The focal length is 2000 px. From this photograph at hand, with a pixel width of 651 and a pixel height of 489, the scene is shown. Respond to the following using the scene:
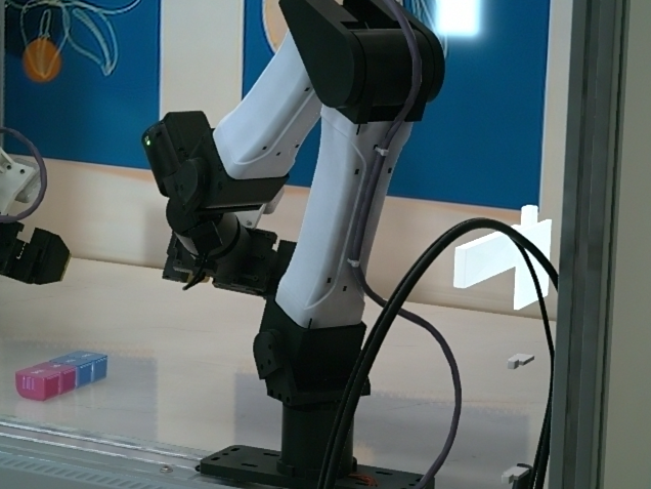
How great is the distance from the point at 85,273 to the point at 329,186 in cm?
106.2

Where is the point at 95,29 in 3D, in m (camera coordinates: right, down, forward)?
(-0.311, -0.291, 2.707)

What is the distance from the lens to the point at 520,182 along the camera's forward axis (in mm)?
2464

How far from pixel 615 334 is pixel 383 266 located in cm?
117.0

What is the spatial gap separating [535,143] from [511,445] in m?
0.631

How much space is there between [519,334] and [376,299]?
70.5 cm

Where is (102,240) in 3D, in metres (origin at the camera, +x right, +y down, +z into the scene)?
(-0.306, -0.006, 2.754)

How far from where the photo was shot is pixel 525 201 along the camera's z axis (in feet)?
8.087

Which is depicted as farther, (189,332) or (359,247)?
(189,332)

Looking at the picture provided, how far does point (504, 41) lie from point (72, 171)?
66.4 cm

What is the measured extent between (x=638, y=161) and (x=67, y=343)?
1.010 m

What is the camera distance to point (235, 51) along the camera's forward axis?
2616 millimetres

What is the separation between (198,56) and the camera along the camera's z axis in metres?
2.642

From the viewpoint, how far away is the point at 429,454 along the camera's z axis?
186.8 cm

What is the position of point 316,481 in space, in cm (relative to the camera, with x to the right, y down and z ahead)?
(-0.7, 20.1, 170.2)

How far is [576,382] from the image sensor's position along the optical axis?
4.321 feet

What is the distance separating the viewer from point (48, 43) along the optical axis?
9.006 feet

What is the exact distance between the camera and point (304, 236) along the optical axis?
1.688 m

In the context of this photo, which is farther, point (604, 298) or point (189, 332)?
point (189, 332)

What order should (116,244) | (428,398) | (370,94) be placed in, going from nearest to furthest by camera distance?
(370,94) → (428,398) → (116,244)

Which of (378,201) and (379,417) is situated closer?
(378,201)

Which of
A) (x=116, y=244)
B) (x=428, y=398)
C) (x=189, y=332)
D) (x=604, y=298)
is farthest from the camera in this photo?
(x=116, y=244)

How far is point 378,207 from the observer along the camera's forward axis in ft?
5.450
